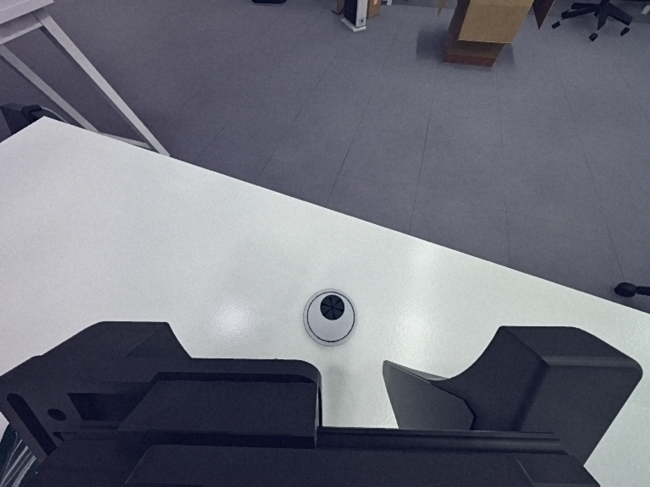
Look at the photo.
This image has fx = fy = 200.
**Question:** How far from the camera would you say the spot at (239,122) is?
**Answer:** Around 1591 millimetres.

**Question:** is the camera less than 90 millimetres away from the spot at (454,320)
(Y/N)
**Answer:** N

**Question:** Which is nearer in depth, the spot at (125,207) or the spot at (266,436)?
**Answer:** The spot at (266,436) is nearer the lens.

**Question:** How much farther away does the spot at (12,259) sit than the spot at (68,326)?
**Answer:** By about 39 millimetres.

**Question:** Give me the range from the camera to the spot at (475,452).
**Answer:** Close to 31 millimetres.

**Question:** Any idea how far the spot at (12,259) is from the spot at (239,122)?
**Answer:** About 1676 millimetres.

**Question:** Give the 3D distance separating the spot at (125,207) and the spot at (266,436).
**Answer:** Estimated: 399 millimetres.

